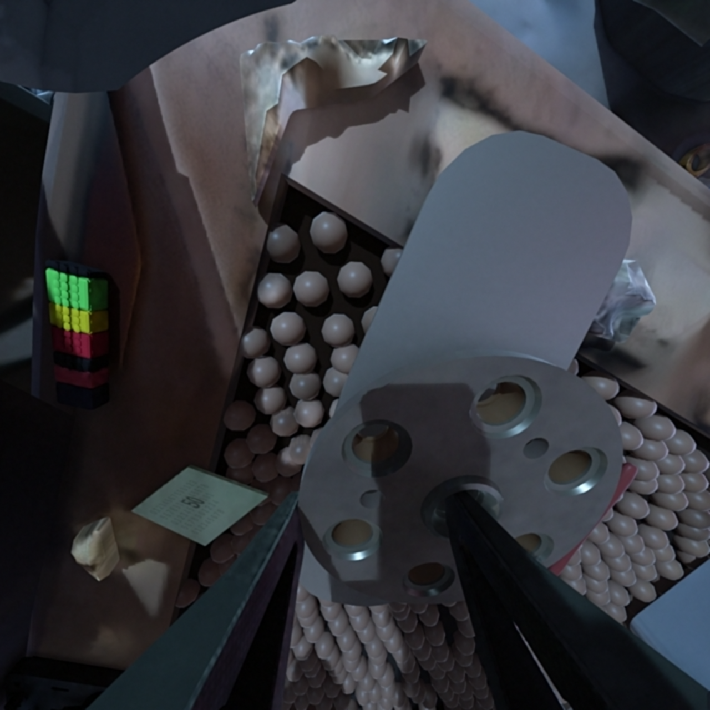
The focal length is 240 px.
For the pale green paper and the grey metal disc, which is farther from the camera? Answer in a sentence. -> Of the pale green paper and the grey metal disc, the more remote from the camera is the pale green paper.
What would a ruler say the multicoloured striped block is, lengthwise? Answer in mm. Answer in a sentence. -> End to end, the multicoloured striped block spans about 78mm.
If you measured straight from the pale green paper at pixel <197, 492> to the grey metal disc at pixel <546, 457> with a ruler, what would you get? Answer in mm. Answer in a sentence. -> The 3D distance between the pale green paper at pixel <197, 492> and the grey metal disc at pixel <546, 457> comes to 201mm.
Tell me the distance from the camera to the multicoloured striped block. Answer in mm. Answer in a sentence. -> The z-distance from the camera to the multicoloured striped block is 123mm.
